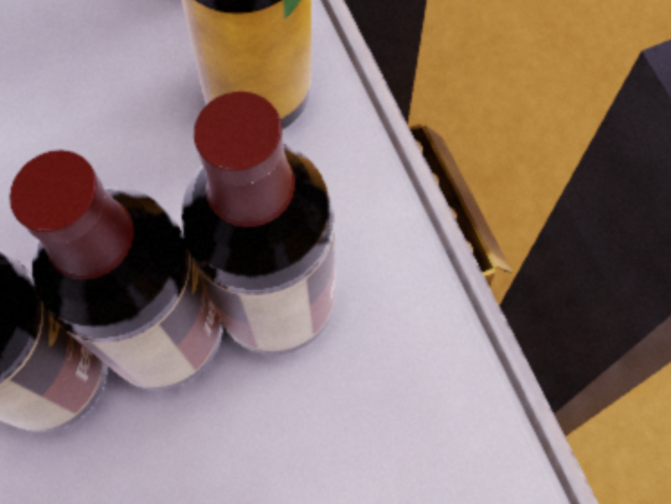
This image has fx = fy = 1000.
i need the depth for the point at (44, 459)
56.6 cm
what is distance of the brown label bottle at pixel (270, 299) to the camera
46.4 cm
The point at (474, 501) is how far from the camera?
56.0 cm
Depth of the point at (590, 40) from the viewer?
196.8 cm
